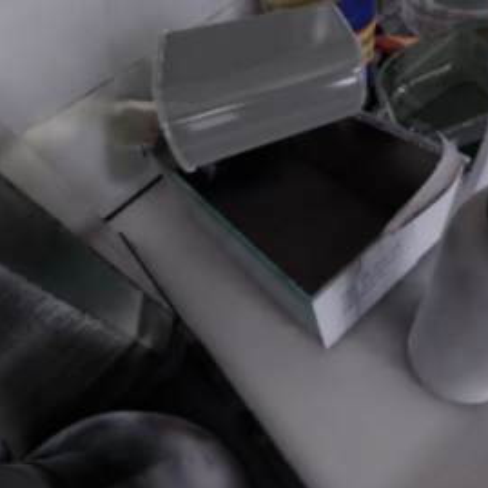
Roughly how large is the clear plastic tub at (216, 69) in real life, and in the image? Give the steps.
True size: about 19.4 cm
Opposite edges: (156, 107), (357, 37)
Size in pixels = sqrt((357 - 156)^2 + (107 - 37)^2) = 213 px
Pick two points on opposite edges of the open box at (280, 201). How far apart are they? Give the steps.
True size: about 20.9 cm
Opposite edges: (229, 252), (363, 119)
Size in pixels = sqrt((363 - 229)^2 + (252 - 119)^2) = 189 px
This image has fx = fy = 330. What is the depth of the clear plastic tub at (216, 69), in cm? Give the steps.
Distance from the camera = focal length * true size / size in pixels = 330 * 19.4 / 213 = 30.1 cm
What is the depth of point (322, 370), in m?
0.342
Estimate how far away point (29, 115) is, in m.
0.440
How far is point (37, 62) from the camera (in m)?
0.414
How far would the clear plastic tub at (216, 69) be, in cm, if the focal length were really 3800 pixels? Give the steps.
Distance from the camera = focal length * true size / size in pixels = 3800 * 19.4 / 213 = 346.1 cm
